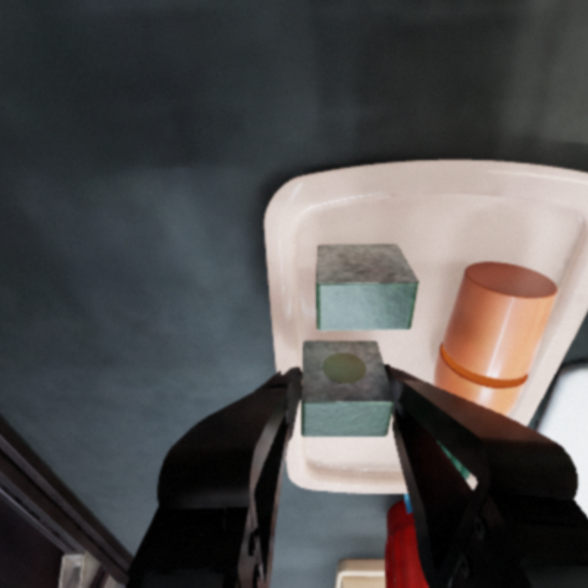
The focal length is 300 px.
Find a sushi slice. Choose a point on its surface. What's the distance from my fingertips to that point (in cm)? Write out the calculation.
Where the fingertips would meet: at (341, 371), depth ≈ 14.6 cm
Sushi slice: at (341, 385), depth ≈ 12.3 cm
Ahead = object depth - fingertip depth = 12.3 - 14.6 = -2.3 cm
Right of the fingertips ≈ -0.1 cm
Down from the fingertips ≈ 0.1 cm
Total distance = √(ahead² + right² + down²) = √((-2.3)² + (-0.1)² + 0.1²) = 2.3 cm
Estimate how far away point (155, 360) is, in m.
0.175
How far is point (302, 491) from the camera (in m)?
0.247
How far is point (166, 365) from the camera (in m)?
0.177
